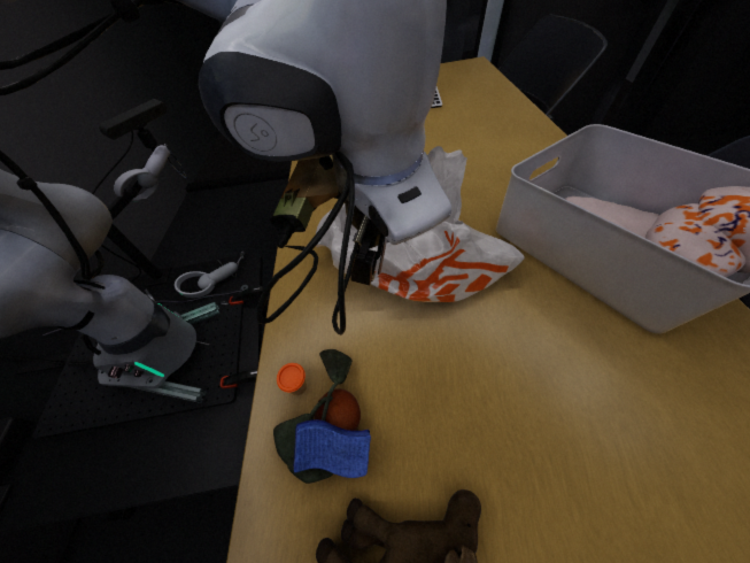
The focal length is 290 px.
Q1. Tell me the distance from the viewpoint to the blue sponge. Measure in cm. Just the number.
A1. 42.2

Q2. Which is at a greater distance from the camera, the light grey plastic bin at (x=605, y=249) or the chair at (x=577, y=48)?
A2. chair

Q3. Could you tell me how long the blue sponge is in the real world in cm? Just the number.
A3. 10.8

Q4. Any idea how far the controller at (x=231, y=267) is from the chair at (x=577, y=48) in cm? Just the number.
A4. 146.4

